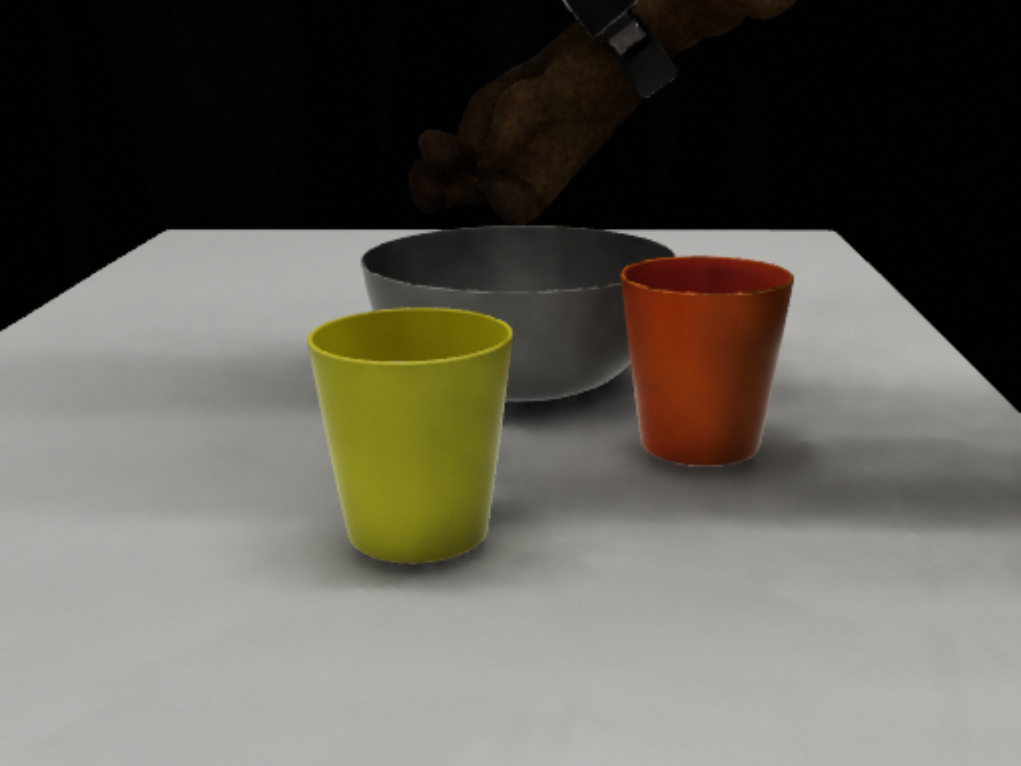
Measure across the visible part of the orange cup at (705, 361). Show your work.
Real span ≈ 6.5 cm
Edge pixels: (630, 361), (777, 361)
Span in pixels = 777 - 630 = 147 px
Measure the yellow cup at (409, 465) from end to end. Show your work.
Real span ≈ 10.5 cm
Edge pixels: (409, 307), (409, 562)
Span in pixels = 562 - 307 = 255 px
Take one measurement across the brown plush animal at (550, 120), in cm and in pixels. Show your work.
Real span ≈ 12.6 cm
Edge pixels: (430, 213), (621, 66)
Span in pixels = sqrt((621 - 430)^2 + (213 - 66)^2) = 241 px
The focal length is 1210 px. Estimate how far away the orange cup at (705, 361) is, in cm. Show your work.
Depth = focal length * real span / span in pixels = 1210 * 6.5 / 147 = 53.5 cm
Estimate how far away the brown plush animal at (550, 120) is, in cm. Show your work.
Depth = focal length * real span / span in pixels = 1210 * 12.6 / 241 = 63.3 cm
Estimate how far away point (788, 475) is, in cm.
54.0
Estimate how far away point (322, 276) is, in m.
0.930
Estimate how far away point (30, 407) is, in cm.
64.1
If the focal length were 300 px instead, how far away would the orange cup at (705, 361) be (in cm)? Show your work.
Depth = focal length * real span / span in pixels = 300 * 6.5 / 147 = 13.3 cm
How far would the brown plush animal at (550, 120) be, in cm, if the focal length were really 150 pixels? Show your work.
Depth = focal length * real span / span in pixels = 150 * 12.6 / 241 = 7.8 cm
